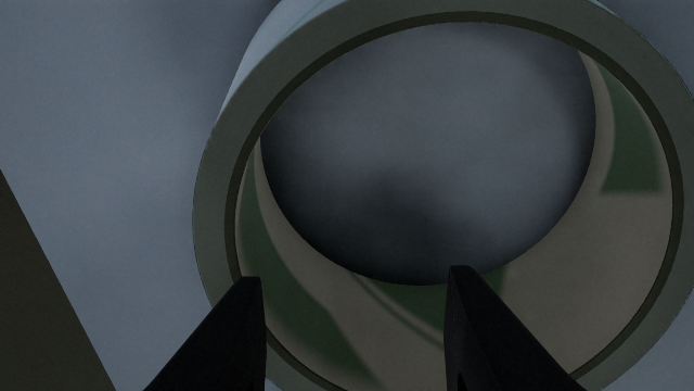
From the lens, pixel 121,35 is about 16.9cm away.
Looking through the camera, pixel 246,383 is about 9.8cm away.
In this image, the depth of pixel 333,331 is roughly 16.6cm.
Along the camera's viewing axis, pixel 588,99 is 17.5cm out.
